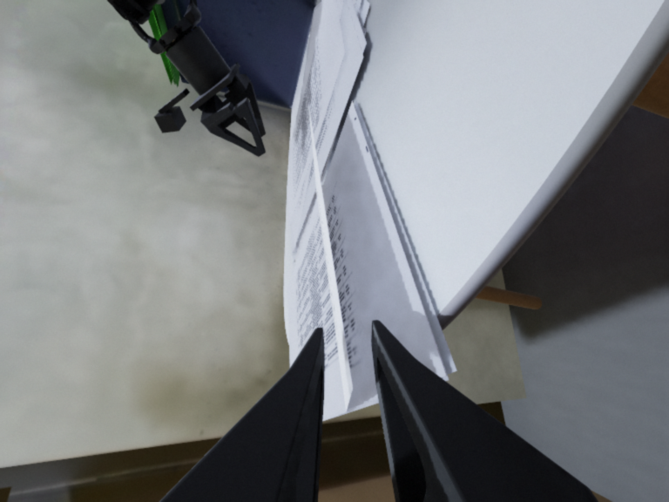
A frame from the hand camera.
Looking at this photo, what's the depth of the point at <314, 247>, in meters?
0.30 meters.
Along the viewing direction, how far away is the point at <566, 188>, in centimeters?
8 centimeters.
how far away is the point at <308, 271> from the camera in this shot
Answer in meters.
0.32 meters.
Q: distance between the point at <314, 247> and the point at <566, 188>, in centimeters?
24 centimeters.
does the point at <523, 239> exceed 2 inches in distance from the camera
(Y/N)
Y.
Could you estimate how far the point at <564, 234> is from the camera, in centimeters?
70 centimeters.
